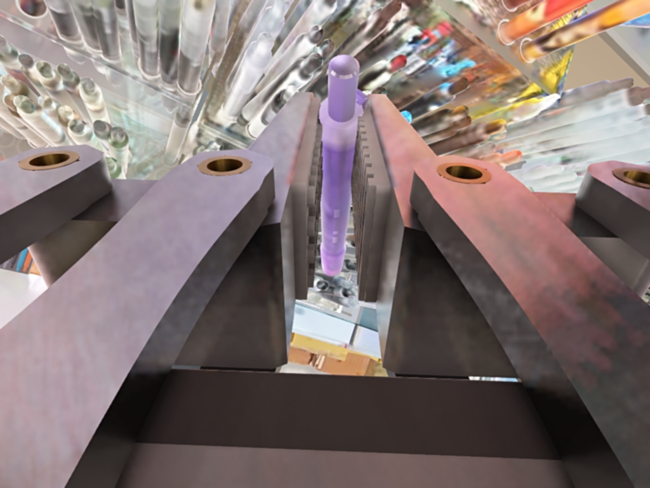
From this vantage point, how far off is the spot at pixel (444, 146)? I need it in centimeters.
Roughly 21.8 cm from the viewpoint.
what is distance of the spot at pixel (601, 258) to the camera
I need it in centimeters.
That's 4.2 cm.
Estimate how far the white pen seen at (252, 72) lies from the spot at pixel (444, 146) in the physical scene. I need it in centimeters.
The distance is about 11.4 cm.
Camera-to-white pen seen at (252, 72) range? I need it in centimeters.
16.6 cm from the camera.
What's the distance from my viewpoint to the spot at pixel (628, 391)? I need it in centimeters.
The depth is 1.9 cm.
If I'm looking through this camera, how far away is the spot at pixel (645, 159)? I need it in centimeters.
It's roughly 25.0 cm from the lens.
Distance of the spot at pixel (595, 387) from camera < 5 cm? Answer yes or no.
Yes
